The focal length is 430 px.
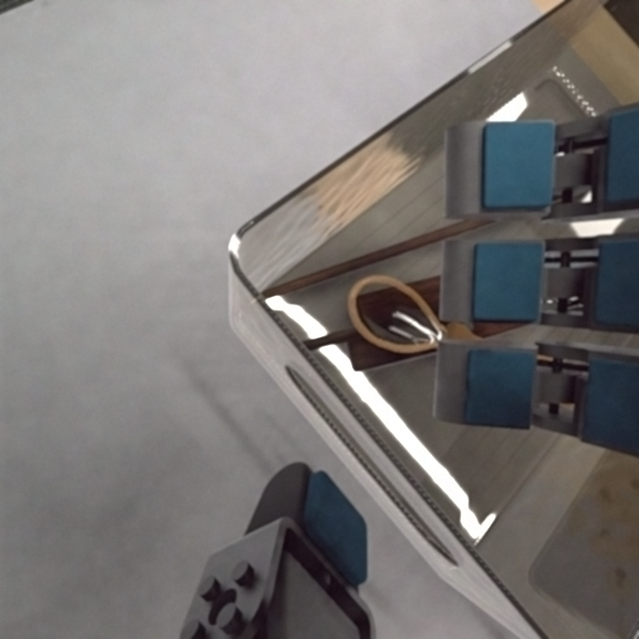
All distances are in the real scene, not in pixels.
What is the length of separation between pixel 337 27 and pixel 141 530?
259 mm

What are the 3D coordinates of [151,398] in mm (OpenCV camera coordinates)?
(-67, 32, 170)

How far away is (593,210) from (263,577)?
4.75 inches

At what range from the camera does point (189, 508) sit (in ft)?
0.542

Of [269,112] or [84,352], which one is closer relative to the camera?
[84,352]

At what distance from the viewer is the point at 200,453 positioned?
0.559 feet

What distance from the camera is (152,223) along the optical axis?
7.27 inches

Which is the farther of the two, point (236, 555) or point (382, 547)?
point (382, 547)

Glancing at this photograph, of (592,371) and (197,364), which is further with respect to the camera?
(197,364)

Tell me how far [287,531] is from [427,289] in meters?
0.135

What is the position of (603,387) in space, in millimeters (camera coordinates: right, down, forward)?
(76, 18, 114)

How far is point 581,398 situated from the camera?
12.3 centimetres

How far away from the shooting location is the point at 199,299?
0.183 m

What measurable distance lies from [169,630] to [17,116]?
21.2cm

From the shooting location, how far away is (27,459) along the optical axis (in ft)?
0.510

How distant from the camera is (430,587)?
0.596 feet

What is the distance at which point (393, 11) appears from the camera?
244 millimetres
